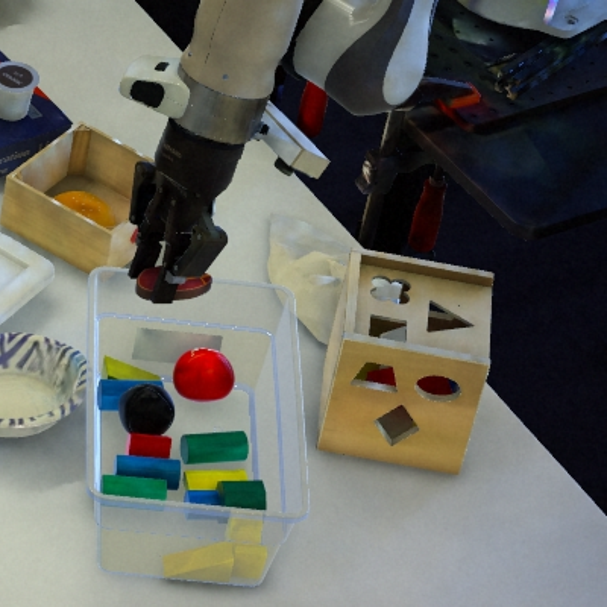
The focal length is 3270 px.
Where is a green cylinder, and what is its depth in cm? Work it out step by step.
Location: (204, 454)
Edge pixels: (180, 449), (248, 445)
Apparent size = sqrt((248 - 180)**2 + (449 - 445)**2) = 68 px
Actual size ~ 6.4 cm
Depth = focal length * actual size / apparent size = 3270 * 6.4 / 68 = 307.8 cm
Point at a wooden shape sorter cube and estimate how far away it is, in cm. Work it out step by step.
Location: (454, 346)
Edge pixels: (389, 462), (425, 261)
Apparent size = sqrt((425 - 389)**2 + (462 - 261)**2) = 204 px
Actual size ~ 19.8 cm
Depth = focal length * actual size / apparent size = 3270 * 19.8 / 204 = 317.4 cm
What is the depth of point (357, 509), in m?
3.08
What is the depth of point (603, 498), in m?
4.28
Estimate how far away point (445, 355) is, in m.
3.05
